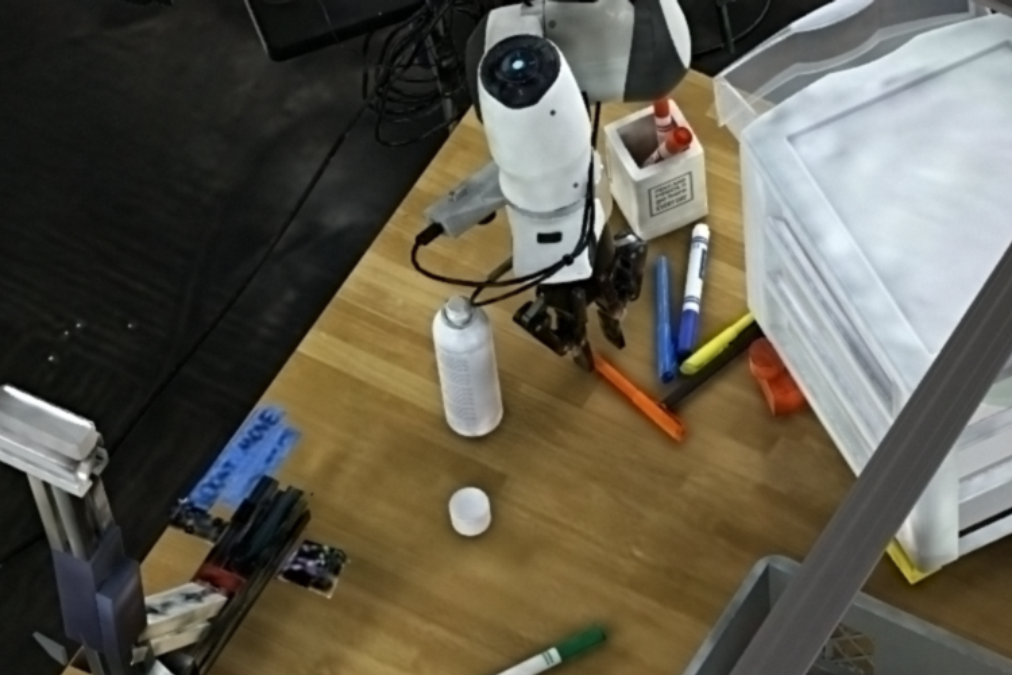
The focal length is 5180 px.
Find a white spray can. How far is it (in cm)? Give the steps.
Location: (483, 411)
Endpoints: (438, 370), (495, 361)
Size in pixels = sqrt((495 - 438)**2 + (370 - 361)**2) = 58 px
Real size ~ 4.9 cm
Depth = focal length * real size / size in pixels = 5180 * 4.9 / 58 = 437.6 cm
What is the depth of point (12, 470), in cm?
544.1
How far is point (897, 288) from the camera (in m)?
4.197
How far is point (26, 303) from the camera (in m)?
5.556
